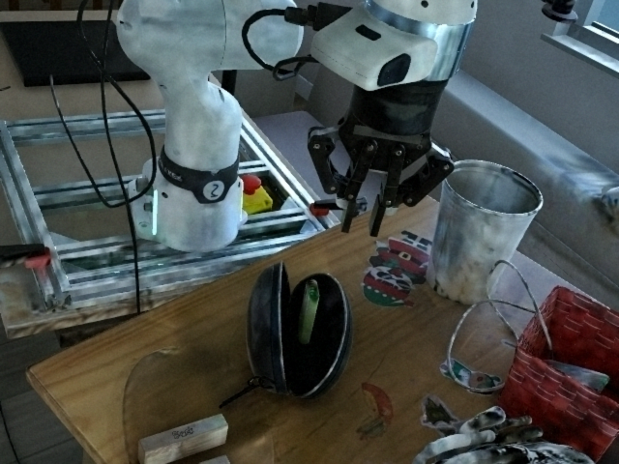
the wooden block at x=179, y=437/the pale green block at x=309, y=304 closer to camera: The wooden block.
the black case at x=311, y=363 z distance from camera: 0.74 meters.
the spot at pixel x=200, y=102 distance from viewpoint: 1.00 meters.
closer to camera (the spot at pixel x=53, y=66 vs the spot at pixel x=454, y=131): The spot at pixel x=53, y=66.
